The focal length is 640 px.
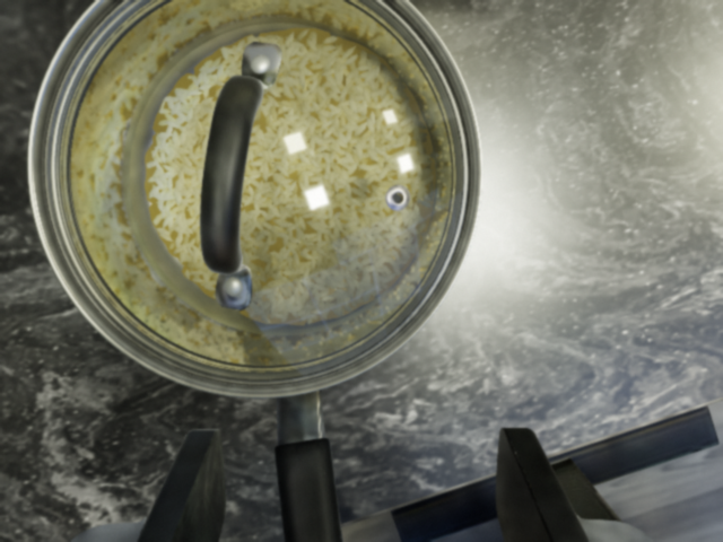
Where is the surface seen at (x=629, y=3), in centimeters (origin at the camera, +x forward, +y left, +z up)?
(33.4, -13.9, 13.9)

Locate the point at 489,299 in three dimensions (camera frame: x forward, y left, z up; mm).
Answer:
(353, -70, -16)

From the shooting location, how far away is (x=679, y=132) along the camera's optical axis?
34.2cm

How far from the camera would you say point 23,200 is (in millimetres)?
349

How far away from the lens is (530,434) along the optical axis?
5.17 inches

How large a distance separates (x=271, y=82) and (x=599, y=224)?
0.203m

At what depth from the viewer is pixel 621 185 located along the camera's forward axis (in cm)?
34.5

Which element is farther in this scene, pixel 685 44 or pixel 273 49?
pixel 685 44

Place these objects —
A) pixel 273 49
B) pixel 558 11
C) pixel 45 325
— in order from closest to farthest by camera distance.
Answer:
pixel 273 49 < pixel 558 11 < pixel 45 325

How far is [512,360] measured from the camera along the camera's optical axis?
357mm

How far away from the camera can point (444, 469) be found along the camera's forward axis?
0.365 metres

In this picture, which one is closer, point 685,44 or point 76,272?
point 76,272

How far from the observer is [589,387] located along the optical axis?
359mm

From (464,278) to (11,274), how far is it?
0.249 metres

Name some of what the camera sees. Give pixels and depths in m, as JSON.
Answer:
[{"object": "silver pot", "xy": [307, 513], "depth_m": 0.254}, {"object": "clear pot lid", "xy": [164, 181], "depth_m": 0.239}]

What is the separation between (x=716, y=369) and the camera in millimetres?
357

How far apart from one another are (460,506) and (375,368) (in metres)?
0.956

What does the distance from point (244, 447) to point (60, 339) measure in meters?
0.119
